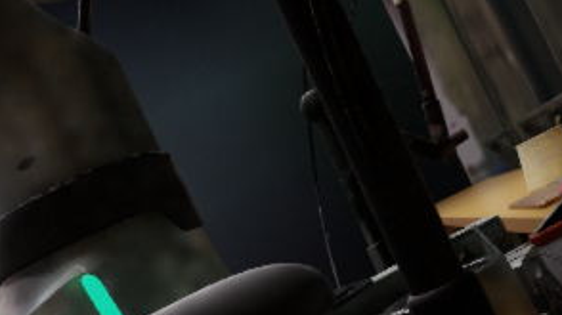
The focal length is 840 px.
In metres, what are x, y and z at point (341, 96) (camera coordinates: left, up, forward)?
(-0.016, 0.016, 0.218)

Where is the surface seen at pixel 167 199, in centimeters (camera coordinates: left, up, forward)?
(6.9, -2.6, 53.2)

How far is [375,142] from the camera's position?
22.7cm

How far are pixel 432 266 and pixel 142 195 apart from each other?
0.321 m

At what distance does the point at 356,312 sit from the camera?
2.054 ft

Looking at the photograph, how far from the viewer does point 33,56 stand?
0.522 m

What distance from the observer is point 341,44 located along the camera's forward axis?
22.9 centimetres

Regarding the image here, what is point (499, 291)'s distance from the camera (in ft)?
0.977

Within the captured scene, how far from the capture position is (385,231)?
23.0 centimetres

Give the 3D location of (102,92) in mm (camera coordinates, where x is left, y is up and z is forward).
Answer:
(109, 40, 537)

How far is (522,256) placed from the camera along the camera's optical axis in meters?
0.356

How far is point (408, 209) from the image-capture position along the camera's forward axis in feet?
0.739

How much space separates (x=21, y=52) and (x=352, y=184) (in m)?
0.424

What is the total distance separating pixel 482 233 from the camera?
62.9 centimetres
